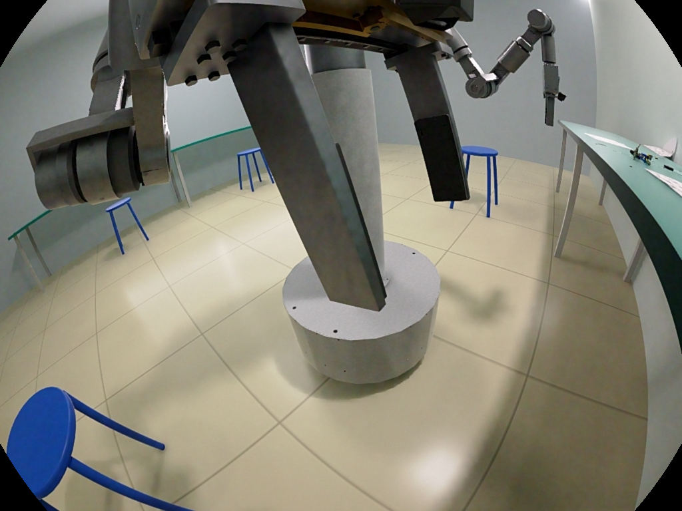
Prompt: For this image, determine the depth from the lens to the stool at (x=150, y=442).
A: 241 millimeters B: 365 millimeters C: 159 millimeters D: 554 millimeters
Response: D: 554 millimeters

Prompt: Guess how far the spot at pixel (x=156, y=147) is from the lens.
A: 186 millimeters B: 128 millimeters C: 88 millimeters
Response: A: 186 millimeters

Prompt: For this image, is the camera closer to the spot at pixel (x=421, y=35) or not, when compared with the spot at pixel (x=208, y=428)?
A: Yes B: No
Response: A: Yes

